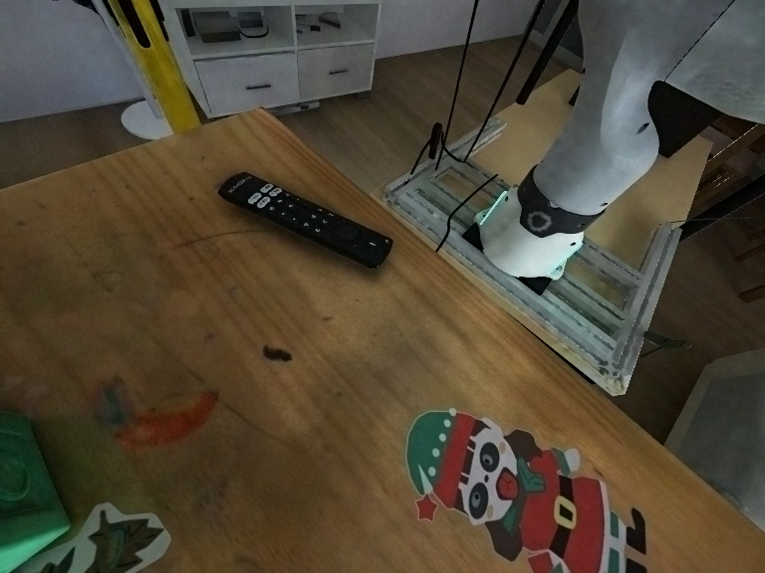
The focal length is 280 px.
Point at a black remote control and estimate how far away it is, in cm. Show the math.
Location: (360, 243)
Endpoints: (224, 182), (387, 256)
Apparent size = sqrt((387 - 224)^2 + (256 - 182)^2) = 179 px
Real size: about 15.8 cm
Depth = focal length * real size / apparent size = 280 * 15.8 / 179 = 24.7 cm
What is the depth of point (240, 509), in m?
0.155
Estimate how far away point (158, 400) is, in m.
0.173
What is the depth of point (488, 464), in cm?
18.6
